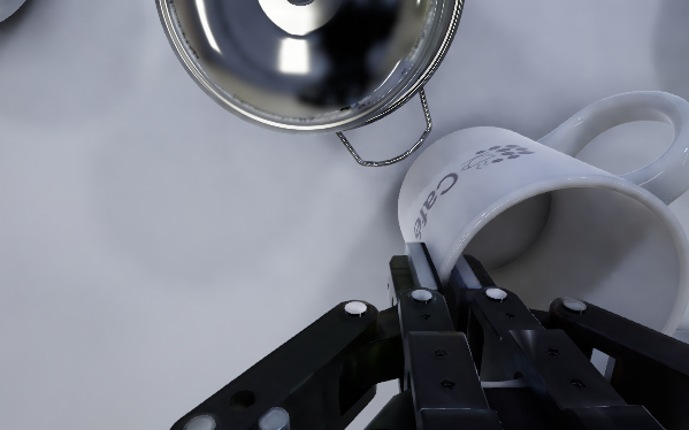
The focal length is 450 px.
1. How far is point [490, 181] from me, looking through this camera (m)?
Roughly 0.146 m from the viewpoint.
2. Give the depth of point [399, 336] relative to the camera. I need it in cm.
It's about 11.4 cm away.
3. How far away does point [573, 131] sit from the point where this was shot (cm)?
20.3 cm from the camera.
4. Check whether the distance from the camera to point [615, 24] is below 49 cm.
yes
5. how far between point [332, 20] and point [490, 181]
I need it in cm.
I'd say 7.1 cm.
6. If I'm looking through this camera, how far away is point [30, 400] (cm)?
Looks like 28.8 cm.
